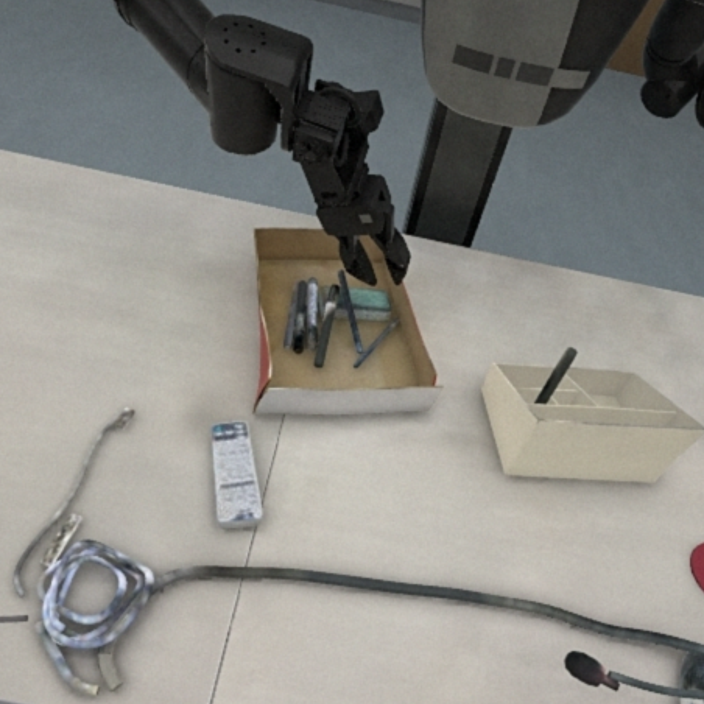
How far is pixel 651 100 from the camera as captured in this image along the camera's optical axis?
3.449 ft

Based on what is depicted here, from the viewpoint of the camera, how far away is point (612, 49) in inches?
32.75

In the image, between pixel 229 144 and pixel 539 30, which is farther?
pixel 539 30

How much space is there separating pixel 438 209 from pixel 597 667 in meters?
0.924

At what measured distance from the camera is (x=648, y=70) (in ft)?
3.358

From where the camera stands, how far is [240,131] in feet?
2.228

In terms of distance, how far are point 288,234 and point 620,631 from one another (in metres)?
0.731

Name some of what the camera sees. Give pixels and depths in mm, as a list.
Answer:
- thick dark cable (225, 572): 641 mm
- cream open storage box (628, 418): 797 mm

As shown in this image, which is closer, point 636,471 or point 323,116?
point 323,116

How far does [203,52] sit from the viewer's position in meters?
0.670

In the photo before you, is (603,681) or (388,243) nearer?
(603,681)

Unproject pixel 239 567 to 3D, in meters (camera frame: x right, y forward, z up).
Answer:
(-0.123, 0.647, -0.237)

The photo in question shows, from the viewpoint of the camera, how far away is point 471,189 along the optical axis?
121.8cm

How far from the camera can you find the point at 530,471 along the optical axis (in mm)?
794

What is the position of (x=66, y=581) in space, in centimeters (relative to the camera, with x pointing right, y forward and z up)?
(-29.1, 60.5, -23.5)

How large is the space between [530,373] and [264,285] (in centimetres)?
43.6

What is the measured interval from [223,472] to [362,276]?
34.2 cm

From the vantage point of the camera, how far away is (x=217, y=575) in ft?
2.100
